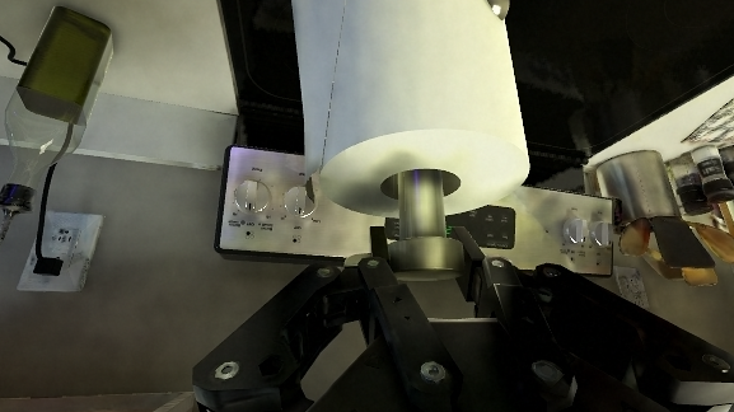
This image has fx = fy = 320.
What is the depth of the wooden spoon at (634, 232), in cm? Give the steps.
Real size ≈ 7.3 cm
Edges: (634, 219), (634, 256)
Apparent size = 256 - 219 = 37 px
Distance from the camera = focal length × real size / apparent size = 320 × 7.3 / 37 = 63.1 cm
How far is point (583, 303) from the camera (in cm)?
10.7
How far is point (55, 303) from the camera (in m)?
0.47
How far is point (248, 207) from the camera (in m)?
0.45
